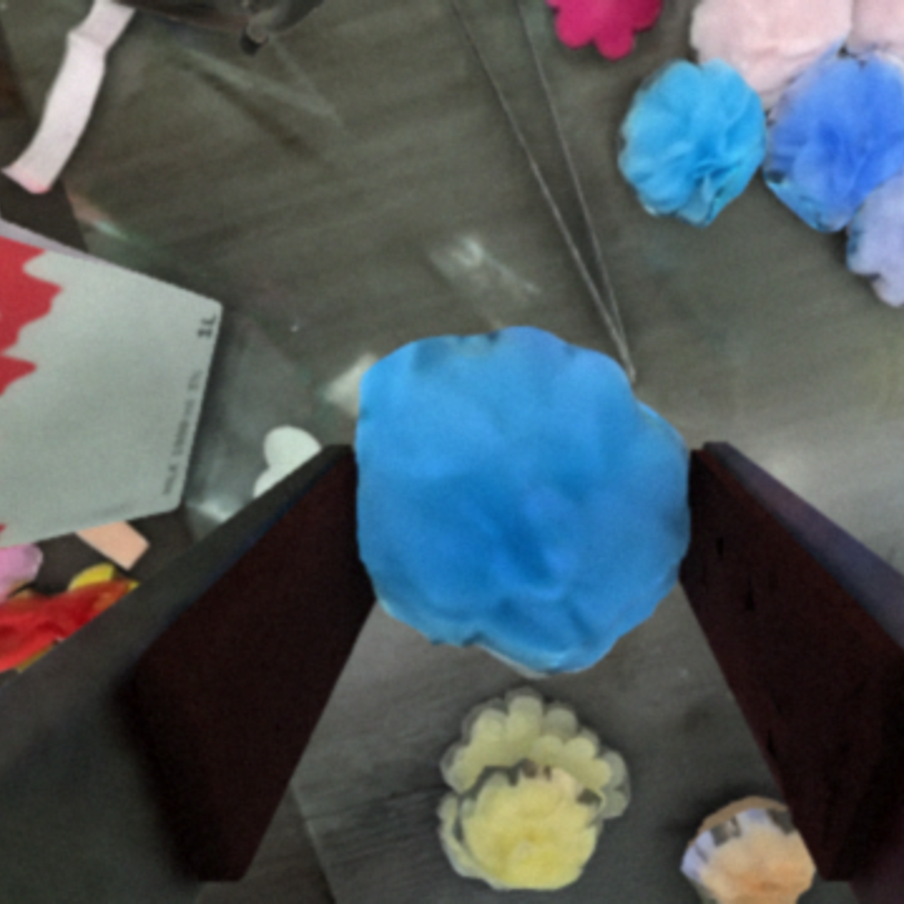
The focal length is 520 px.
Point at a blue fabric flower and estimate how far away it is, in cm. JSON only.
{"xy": [558, 503], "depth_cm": 6.5}
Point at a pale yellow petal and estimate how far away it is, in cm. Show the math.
Position in the image: (573, 754)
Endpoints: (545, 735), (604, 785)
Apparent size = sqrt((604 - 545)^2 + (785 - 735)^2) = 77 px
Real size: about 3.0 cm
Distance from the camera = focal length * real size / apparent size = 520 * 3.0 / 77 = 20.3 cm
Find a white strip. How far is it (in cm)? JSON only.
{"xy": [74, 84], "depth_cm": 17.5}
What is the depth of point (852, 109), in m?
0.170
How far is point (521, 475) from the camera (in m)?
0.064
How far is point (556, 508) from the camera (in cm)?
6.5
